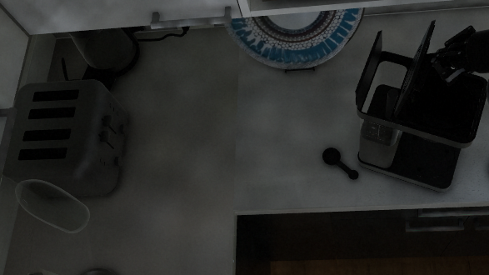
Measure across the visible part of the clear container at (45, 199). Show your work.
Real size ≈ 9.6 cm
Edge pixels: (42, 221), (60, 188)
Size in the image = sqrt((60 - 42)^2 + (221 - 188)^2) = 38 px
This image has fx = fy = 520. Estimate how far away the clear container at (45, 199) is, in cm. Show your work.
Depth = focal length * real size / size in the image = 520 * 9.6 / 38 = 131.4 cm
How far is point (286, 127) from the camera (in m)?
1.55
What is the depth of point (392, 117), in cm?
114.0
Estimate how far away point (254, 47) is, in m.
1.60
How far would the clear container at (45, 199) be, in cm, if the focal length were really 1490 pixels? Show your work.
Depth = focal length * real size / size in the image = 1490 * 9.6 / 38 = 376.4 cm
